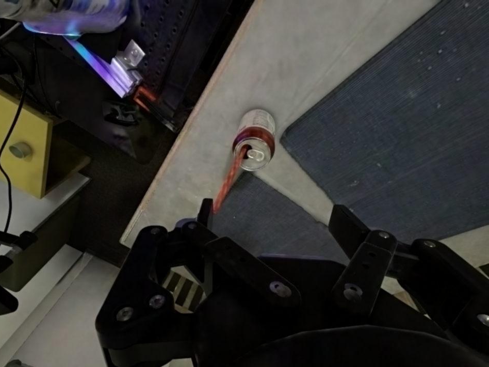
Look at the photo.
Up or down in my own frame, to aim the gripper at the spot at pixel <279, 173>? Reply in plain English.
To aim directly at the spot at pixel <279, 173>, the end effector must shift, in its own frame, down.
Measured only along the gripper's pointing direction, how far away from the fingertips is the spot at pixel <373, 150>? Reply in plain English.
Looking down the gripper's axis, the fingertips are behind the spot at pixel <373, 150> by 257 mm.
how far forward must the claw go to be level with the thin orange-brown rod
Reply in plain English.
Moving straight along its axis, the tool tip reaches the level of the thin orange-brown rod after 86 mm.
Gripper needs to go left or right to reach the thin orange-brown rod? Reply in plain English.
Horizontally, the thin orange-brown rod is offset from the gripper to the left.
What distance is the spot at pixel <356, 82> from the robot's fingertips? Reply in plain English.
The gap from the gripper tips to the spot at pixel <356, 82> is around 305 mm.
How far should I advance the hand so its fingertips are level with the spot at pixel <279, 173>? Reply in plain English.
The forward offset of the spot at pixel <279, 173> from the gripper's fingertips along the approach axis is 297 mm.
